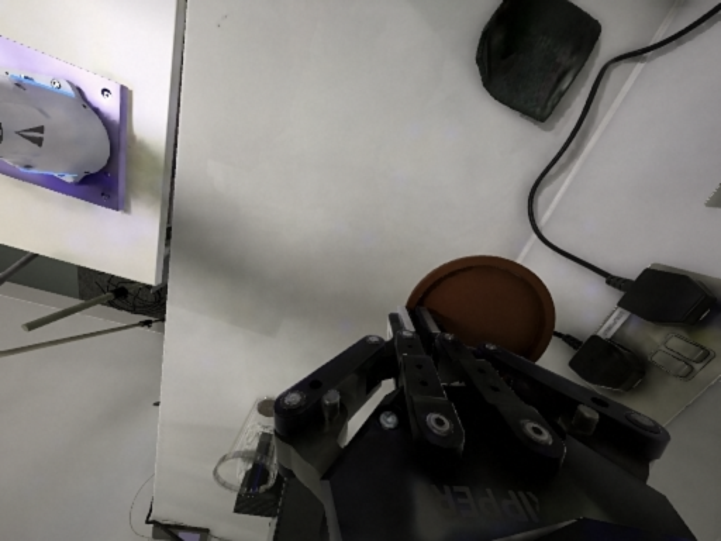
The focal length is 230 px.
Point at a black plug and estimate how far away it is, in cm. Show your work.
Location: (628, 369)
Endpoints: (594, 384), (609, 338)
Span in pixels = √((609 - 594)² + (384 - 338)²) = 48 px
Real span ≈ 5.0 cm
Depth = focal length × real span / span in pixels = 230 × 5.0 / 48 = 24.0 cm
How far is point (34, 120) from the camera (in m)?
0.359
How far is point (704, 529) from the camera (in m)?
0.170
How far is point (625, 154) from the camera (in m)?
0.297
